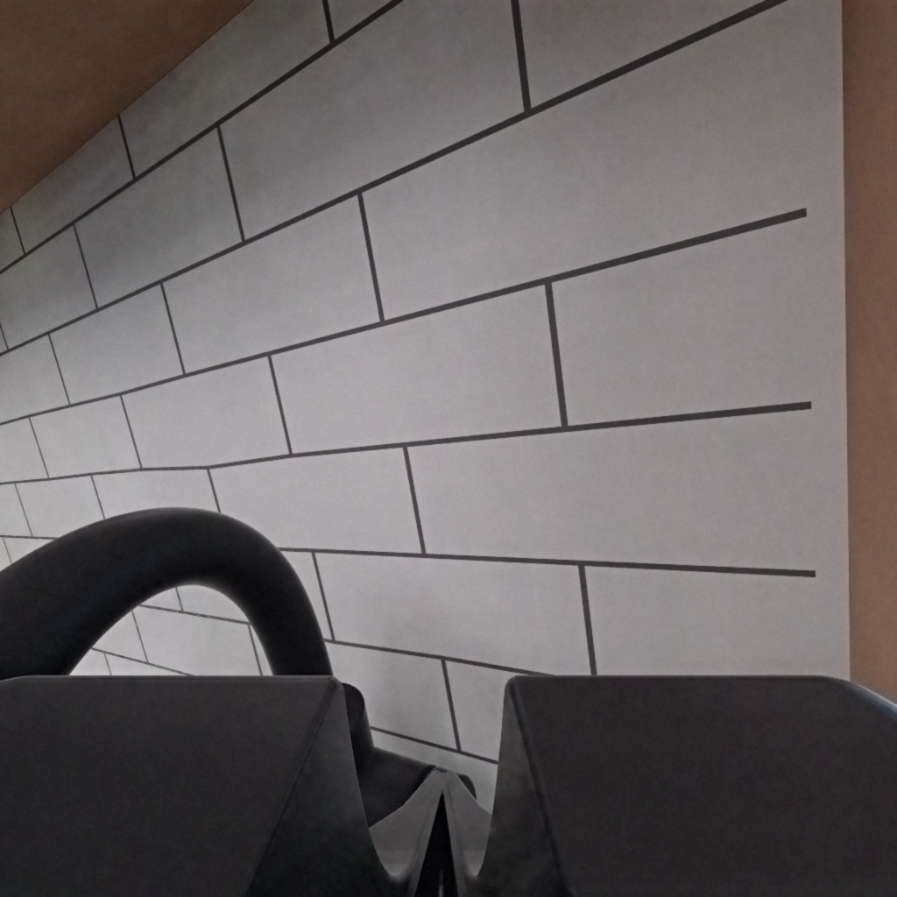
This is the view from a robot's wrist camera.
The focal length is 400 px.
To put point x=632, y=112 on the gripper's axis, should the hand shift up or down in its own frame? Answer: up
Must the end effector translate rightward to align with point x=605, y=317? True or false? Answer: true
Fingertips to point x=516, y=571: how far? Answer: 59 millimeters
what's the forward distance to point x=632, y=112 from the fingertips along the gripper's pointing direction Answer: 10 millimeters
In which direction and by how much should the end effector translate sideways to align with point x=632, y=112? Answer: 40 millimeters right
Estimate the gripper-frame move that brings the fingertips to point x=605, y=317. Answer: 38 millimeters right, 120 millimeters up and 11 millimeters forward
